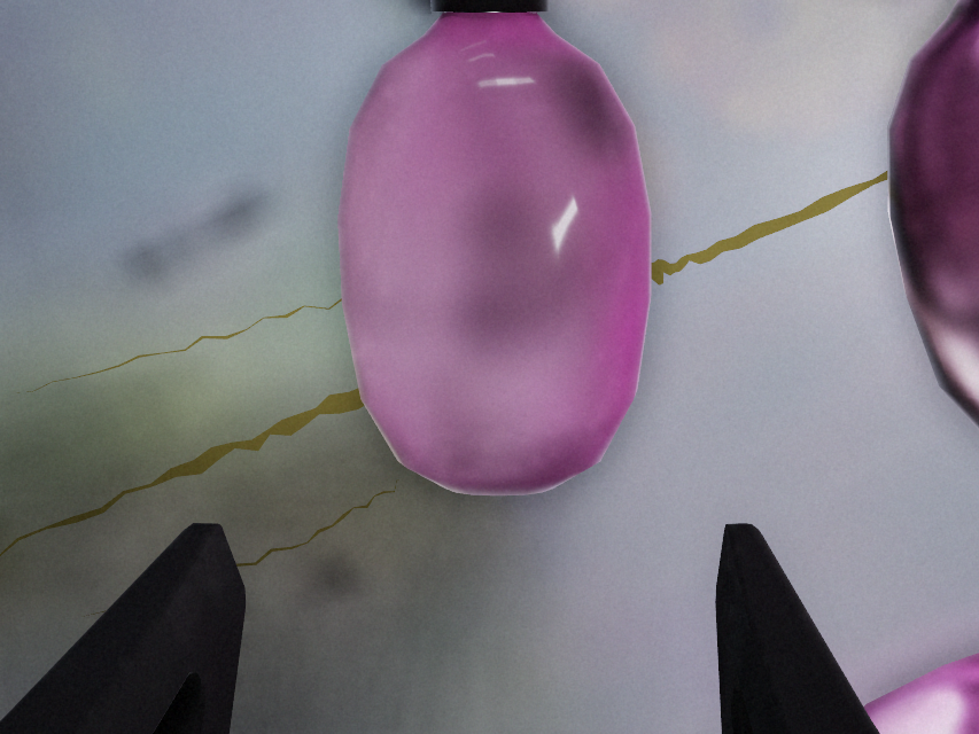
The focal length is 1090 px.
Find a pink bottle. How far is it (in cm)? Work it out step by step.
Pixel: (519, 176)
Endpoints: (339, 253), (650, 253)
Span in the image = 650 - 339 = 311 px
Real span: about 3.9 cm
Distance from the camera = focal length * real span / span in the image = 1090 * 3.9 / 311 = 13.7 cm
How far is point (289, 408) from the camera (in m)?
0.161
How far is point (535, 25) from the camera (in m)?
0.130
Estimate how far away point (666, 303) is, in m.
0.156
